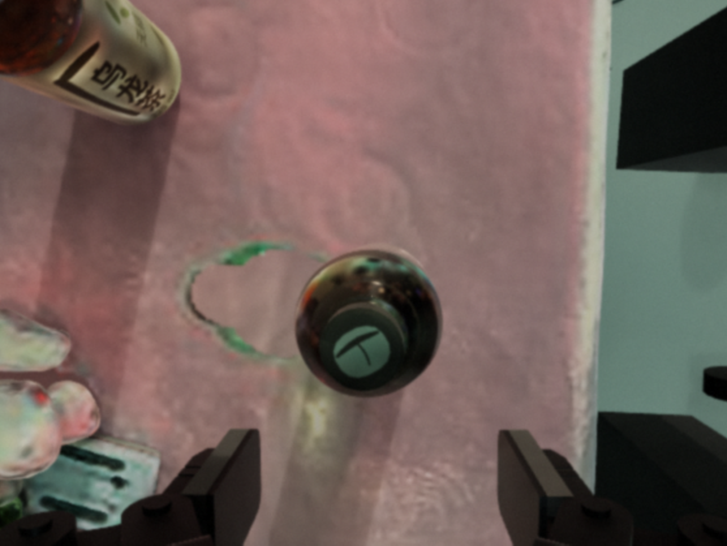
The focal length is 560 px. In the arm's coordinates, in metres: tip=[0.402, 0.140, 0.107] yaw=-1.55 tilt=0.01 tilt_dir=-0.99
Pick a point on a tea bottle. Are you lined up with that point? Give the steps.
Tea bottle: pixel (57, 47)
Where the gripper would land: (380, 384)
Error right in the image ≈ -0.137 m
Error up in the image ≈ 0.136 m
Image right, in the arm's axes = (cos(yaw), sin(yaw)) = (cos(-1.55), sin(-1.55)) = (0.021, -1.000)
Image up, in the arm's axes = (-sin(yaw), cos(yaw)) = (1.000, 0.021)
Move = error right × image right + error up × image up = -0.137 × (0.021, -1.000) + 0.136 × (1.000, 0.021) = (0.133, 0.140) m
Goal = tip + move = (0.402, 0.140) + (0.133, 0.140) = (0.535, 0.280) m
Length of the move = √(0.133² + 0.140²) = 0.193 m
Lined up (within 0.02 m)? 0.193 ≥ 0.02, so no
